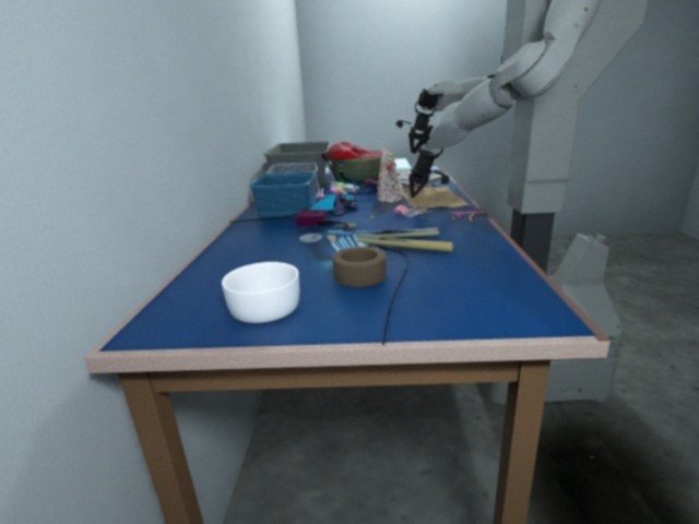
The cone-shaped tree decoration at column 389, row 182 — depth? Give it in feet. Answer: The camera is 4.9 feet from the cone-shaped tree decoration at column 389, row 182.
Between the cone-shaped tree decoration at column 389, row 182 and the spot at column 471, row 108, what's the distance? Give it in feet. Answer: Somewhere around 1.4 feet.
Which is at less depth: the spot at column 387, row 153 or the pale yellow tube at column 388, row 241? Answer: The pale yellow tube at column 388, row 241, by the look of it.
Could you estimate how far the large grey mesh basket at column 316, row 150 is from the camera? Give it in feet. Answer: About 7.1 feet.
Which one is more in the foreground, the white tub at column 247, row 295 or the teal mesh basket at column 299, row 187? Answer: The white tub is closer.
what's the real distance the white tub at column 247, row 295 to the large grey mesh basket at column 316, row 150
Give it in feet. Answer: Roughly 5.1 feet.
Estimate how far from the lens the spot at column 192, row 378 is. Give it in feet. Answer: 2.5 feet from the camera.
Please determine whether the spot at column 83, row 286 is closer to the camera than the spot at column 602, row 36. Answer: Yes.
